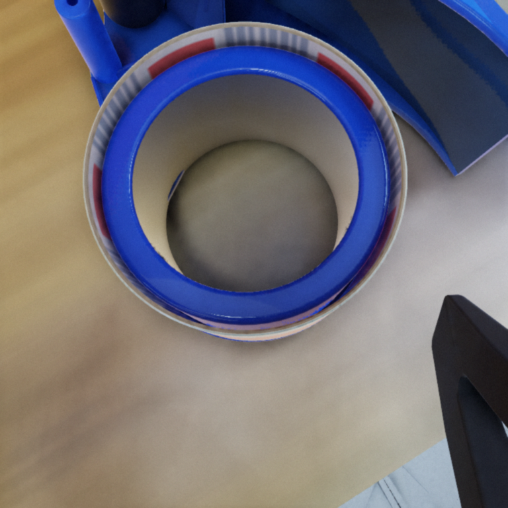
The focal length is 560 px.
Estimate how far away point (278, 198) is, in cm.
19.0
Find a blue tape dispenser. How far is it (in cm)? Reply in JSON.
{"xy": [138, 173], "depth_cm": 14.8}
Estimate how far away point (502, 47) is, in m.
0.13
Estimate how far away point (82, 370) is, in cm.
17.9
